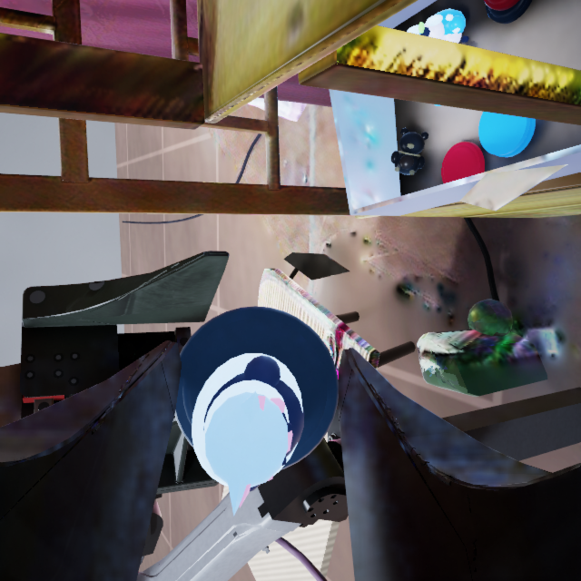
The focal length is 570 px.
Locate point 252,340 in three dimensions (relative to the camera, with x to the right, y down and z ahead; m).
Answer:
(-0.010, 0.013, 0.152)

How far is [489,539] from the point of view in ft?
0.17

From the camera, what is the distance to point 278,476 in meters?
0.52

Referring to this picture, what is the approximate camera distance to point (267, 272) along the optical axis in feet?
3.07

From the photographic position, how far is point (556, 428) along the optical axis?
2.336 ft

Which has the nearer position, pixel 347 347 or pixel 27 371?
pixel 27 371

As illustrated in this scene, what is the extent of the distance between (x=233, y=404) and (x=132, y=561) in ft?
0.12

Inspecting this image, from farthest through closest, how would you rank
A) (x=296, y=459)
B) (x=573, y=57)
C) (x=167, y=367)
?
(x=573, y=57) → (x=296, y=459) → (x=167, y=367)

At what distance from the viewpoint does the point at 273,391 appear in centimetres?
13.1

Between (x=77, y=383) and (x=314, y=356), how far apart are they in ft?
0.65

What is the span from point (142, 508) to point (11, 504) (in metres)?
0.06

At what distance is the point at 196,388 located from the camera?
151mm

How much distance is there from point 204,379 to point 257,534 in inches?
16.75

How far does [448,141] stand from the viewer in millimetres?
506

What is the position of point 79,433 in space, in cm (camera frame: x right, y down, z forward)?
(-3.1, 2.1, 8.3)

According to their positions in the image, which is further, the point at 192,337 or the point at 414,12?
the point at 414,12

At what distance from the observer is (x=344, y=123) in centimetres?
53.6
